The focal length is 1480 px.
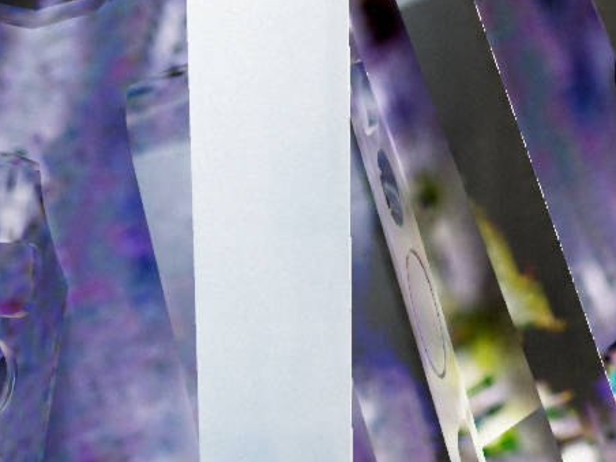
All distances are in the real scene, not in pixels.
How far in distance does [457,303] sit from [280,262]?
140 mm

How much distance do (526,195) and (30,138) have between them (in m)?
0.068

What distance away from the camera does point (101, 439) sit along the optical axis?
21.8cm

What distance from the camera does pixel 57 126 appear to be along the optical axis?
19.6 cm

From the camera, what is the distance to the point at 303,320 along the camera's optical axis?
3.74 inches

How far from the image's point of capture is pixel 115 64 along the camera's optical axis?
197mm

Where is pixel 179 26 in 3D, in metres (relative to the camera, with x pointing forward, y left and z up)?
(0.200, 0.017, 0.028)

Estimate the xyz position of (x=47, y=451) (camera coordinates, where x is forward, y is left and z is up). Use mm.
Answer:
(217, 38, -32)

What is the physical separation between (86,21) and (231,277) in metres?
0.108

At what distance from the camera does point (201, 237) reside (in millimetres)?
94

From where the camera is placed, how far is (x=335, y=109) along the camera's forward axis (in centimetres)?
9.2

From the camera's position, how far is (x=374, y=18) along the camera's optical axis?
21.5 centimetres

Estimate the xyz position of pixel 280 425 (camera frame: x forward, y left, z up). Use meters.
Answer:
(0.097, 0.002, -0.013)

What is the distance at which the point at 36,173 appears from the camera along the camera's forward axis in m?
0.197

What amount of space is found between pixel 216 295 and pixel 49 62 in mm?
107

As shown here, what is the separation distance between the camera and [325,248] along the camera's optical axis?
0.309ft
